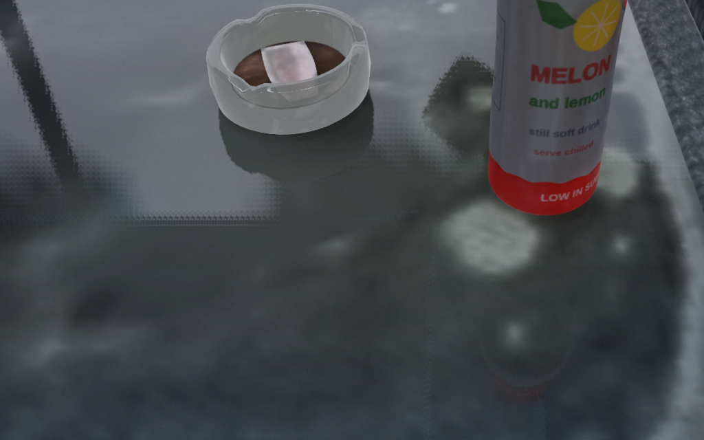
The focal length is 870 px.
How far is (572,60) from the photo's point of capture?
1.318ft

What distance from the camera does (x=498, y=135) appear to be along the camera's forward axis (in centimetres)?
45.3

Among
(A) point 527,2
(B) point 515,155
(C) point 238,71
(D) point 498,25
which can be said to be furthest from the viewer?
(C) point 238,71

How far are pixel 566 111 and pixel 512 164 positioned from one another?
45 mm

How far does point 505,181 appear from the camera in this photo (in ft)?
1.530

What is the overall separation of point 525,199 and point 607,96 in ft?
0.227

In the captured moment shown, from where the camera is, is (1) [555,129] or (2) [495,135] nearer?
(1) [555,129]

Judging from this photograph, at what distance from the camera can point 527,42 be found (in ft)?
1.319

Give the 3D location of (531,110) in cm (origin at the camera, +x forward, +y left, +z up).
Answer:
(42.5, -8.8, 5.4)

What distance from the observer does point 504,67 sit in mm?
425

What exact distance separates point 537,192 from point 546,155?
26 mm

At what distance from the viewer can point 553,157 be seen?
44.0 centimetres

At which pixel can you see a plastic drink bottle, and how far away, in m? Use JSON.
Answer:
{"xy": [546, 110], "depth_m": 0.422}

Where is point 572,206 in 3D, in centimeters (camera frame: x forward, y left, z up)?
(46.6, -11.8, 0.7)

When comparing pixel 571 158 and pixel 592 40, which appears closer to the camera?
pixel 592 40

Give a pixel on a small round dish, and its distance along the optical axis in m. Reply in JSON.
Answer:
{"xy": [346, 74], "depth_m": 0.533}

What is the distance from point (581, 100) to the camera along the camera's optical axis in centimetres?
41.8

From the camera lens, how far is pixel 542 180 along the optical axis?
452 millimetres
